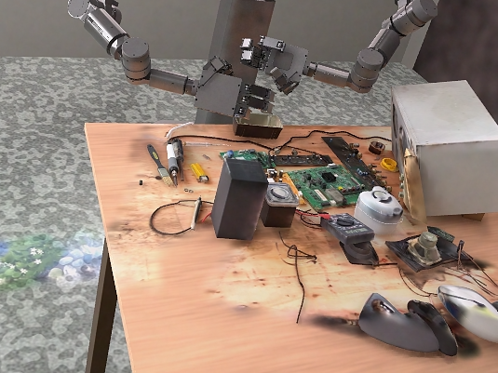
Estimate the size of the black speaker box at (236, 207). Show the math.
Actual size ≈ 17.4 cm
Edge pixels: (229, 238), (249, 161)
Size in the image = sqrt((249 - 229)^2 + (238 - 161)^2) = 80 px
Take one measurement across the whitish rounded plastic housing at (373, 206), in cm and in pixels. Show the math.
Actual size ≈ 10.7 cm
Edge pixels: (359, 196), (397, 224)
Size in the image = sqrt((397 - 359)^2 + (224 - 196)^2) = 47 px
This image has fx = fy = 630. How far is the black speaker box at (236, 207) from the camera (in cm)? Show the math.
Depth = focal length * actual size / size in the image = 630 * 17.4 / 80 = 137.0 cm
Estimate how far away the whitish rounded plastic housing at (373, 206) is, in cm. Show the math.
Depth = focal length * actual size / size in the image = 630 * 10.7 / 47 = 143.4 cm
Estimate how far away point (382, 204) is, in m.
1.455
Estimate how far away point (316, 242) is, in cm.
140.2
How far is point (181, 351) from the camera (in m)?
1.071
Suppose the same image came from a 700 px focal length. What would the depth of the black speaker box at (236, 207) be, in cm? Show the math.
Depth = focal length * actual size / size in the image = 700 * 17.4 / 80 = 152.2 cm
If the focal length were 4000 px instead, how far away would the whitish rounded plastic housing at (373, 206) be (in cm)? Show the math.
Depth = focal length * actual size / size in the image = 4000 * 10.7 / 47 = 910.6 cm
